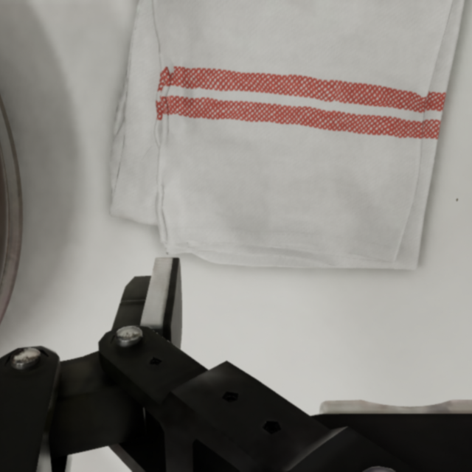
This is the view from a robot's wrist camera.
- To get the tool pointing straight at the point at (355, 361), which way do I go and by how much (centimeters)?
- You point straight at the point at (355, 361) after moving 5.1 cm right and 13.4 cm down.
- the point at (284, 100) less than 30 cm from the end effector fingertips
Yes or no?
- yes
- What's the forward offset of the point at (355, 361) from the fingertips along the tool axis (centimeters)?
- The along-axis distance from the fingertips to the point at (355, 361) works out to 13.8 cm.
